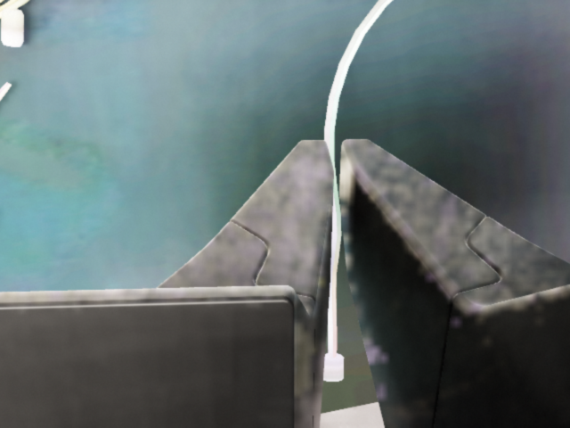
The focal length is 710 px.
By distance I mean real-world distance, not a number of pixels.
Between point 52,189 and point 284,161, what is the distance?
0.106m

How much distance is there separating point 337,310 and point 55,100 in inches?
3.71

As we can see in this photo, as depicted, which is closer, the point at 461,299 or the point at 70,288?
the point at 461,299

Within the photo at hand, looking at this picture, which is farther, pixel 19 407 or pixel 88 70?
pixel 88 70

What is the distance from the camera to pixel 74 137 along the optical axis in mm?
179

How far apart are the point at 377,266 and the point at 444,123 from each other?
0.331 ft

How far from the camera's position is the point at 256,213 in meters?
0.080

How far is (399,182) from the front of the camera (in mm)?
89

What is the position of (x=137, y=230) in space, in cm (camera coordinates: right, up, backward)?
(-3.9, -0.4, -19.1)

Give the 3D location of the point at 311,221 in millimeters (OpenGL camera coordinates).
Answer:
(3, -1, -78)

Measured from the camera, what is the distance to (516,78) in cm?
17.4

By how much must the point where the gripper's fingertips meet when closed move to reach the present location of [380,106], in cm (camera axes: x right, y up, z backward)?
(1.7, 2.0, -6.4)

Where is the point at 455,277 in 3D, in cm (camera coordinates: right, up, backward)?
(1.6, -0.6, -6.5)

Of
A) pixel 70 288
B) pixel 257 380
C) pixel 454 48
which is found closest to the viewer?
pixel 257 380

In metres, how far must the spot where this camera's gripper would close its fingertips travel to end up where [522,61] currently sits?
0.084

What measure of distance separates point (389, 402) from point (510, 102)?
112mm

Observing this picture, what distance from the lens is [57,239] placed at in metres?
0.191

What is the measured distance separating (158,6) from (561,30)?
0.314 feet

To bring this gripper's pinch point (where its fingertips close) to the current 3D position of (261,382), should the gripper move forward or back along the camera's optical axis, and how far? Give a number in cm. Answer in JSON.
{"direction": "back", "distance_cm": 7.2}

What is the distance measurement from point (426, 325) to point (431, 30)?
0.376ft

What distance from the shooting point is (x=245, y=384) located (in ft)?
0.133

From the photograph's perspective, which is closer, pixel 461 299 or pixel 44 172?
pixel 461 299

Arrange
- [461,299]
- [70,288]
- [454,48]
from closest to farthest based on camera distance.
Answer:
[461,299] → [454,48] → [70,288]

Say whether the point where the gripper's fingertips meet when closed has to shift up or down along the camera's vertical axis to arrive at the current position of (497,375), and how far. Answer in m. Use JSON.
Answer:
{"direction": "down", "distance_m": 0.019}

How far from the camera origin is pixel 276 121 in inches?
7.01

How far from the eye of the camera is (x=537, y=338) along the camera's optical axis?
4.7cm

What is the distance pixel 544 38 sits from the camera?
170 mm
